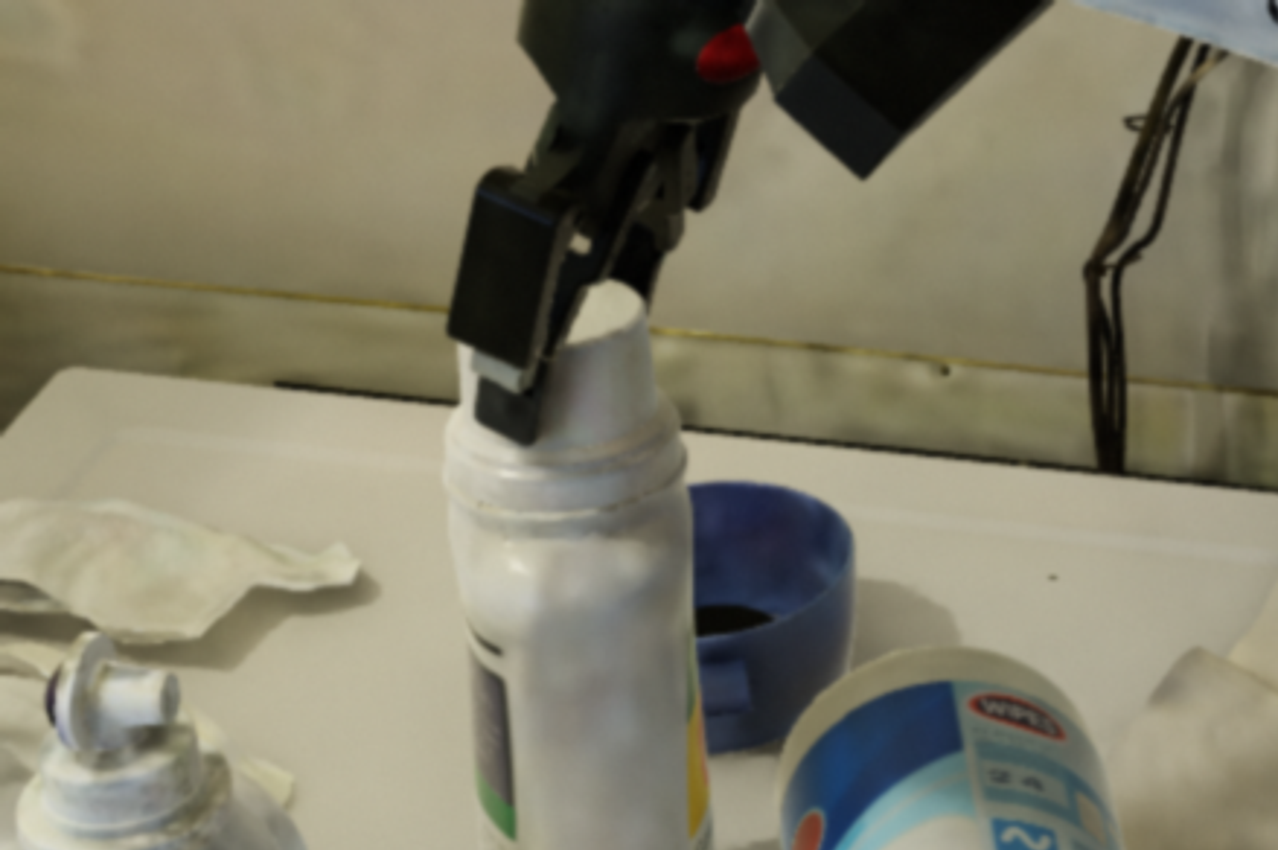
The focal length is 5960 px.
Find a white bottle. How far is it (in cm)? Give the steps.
Pixel: (566, 755)
Opposite edges: (474, 753), (704, 732)
Size in the image = √((704 − 474)² + (753 − 732)²) = 231 px
True size ≈ 7.2 cm
Distance from the camera = focal length × true size / size in the image = 5960 × 7.2 / 231 = 185.8 cm
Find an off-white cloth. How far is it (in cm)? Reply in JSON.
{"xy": [129, 583], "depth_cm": 215.9}
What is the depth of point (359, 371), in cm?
242.1
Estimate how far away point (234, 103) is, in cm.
238.0
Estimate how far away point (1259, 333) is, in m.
2.271
